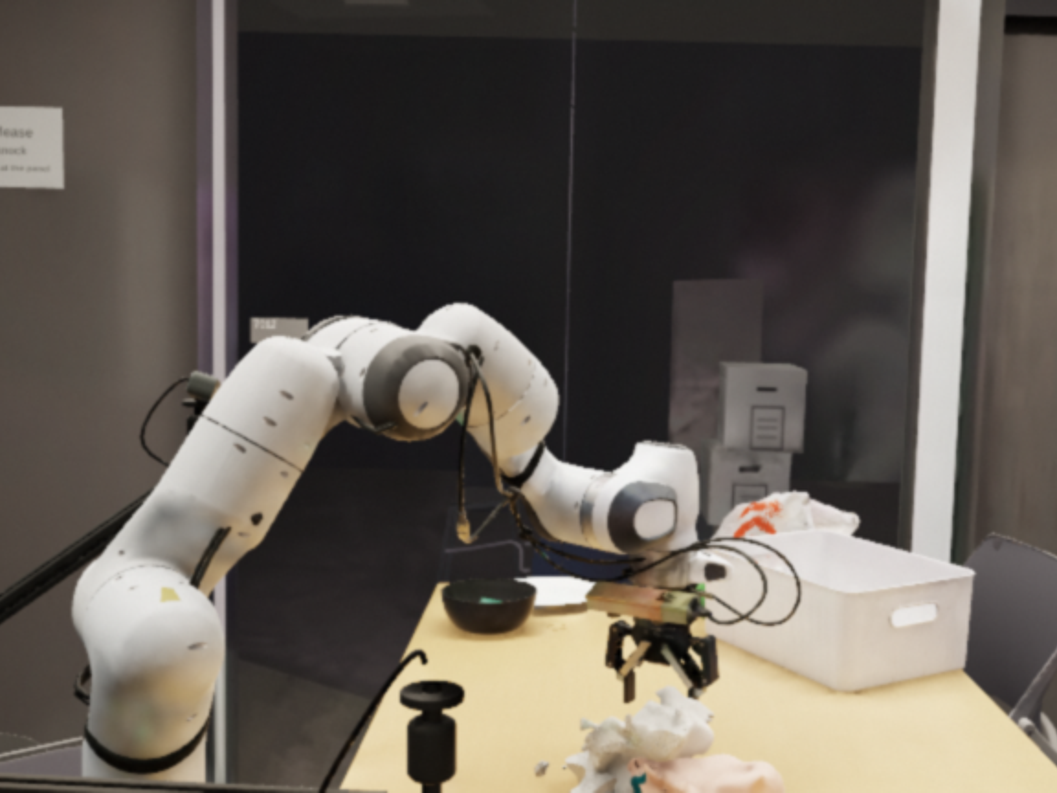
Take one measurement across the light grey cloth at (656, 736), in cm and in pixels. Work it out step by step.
Physical size ≈ 18.4 cm
Edges: (570, 769), (713, 715)
Size in pixels = √((713 - 570)² + (769 - 715)²) = 153 px
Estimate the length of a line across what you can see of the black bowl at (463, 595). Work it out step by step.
Physical size ≈ 15.5 cm
Edges: (444, 606), (533, 606)
Size in pixels = 533 - 444 = 89 px
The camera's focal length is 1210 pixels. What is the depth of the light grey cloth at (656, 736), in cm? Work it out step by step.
Depth = focal length · physical size / size in pixels = 1210 · 18.4 / 153 = 145.5 cm
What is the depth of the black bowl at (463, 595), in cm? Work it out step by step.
Depth = focal length · physical size / size in pixels = 1210 · 15.5 / 89 = 210.7 cm
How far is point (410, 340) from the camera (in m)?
1.174
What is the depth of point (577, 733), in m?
1.667
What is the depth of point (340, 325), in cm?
125.2
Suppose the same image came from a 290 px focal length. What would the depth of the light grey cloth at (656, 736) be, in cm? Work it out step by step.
Depth = focal length · physical size / size in pixels = 290 · 18.4 / 153 = 34.9 cm
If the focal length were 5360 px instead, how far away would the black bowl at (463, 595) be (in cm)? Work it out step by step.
Depth = focal length · physical size / size in pixels = 5360 · 15.5 / 89 = 933.5 cm
